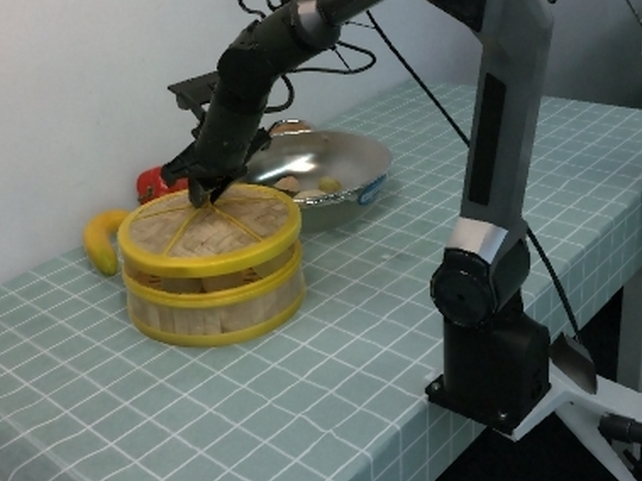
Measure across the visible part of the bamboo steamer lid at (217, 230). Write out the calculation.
Real size ≈ 21.7 cm
Edge pixels: (117, 241), (301, 222)
Apparent size = √((301 − 117)² + (241 − 222)²) = 185 px
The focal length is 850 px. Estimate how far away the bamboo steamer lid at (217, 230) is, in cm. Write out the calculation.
Distance = focal length × real size ÷ apparent size = 850 × 21.7 ÷ 185 = 99.7 cm
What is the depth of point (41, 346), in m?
1.004
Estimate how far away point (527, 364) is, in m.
0.751
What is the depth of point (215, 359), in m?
0.945
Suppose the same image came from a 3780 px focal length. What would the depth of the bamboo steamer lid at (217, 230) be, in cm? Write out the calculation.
Distance = focal length × real size ÷ apparent size = 3780 × 21.7 ÷ 185 = 443.4 cm
